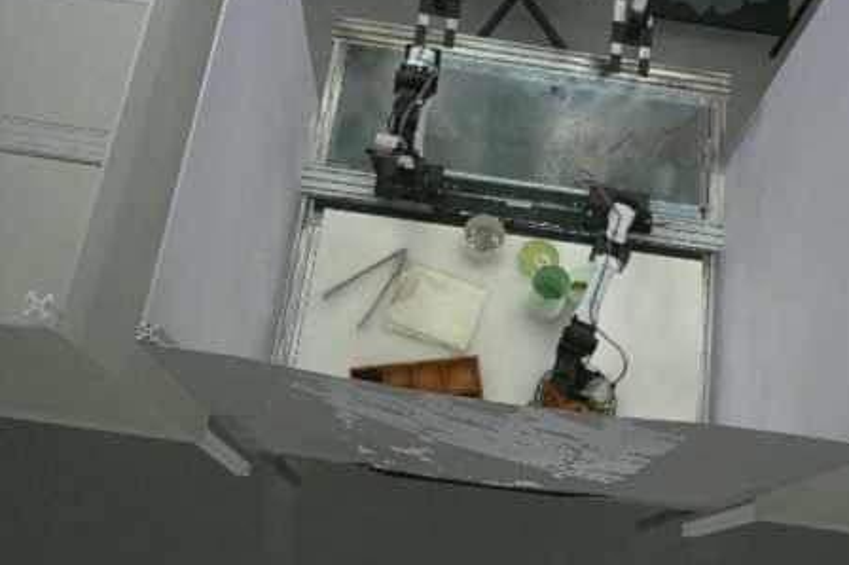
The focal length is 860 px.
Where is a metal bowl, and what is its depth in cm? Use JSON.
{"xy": [484, 249], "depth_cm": 245.7}
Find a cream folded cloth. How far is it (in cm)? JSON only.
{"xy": [431, 315], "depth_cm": 238.2}
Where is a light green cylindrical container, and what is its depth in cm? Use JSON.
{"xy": [546, 287], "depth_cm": 243.7}
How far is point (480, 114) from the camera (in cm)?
259.4
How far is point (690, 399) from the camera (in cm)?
238.2
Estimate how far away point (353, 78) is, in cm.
259.9
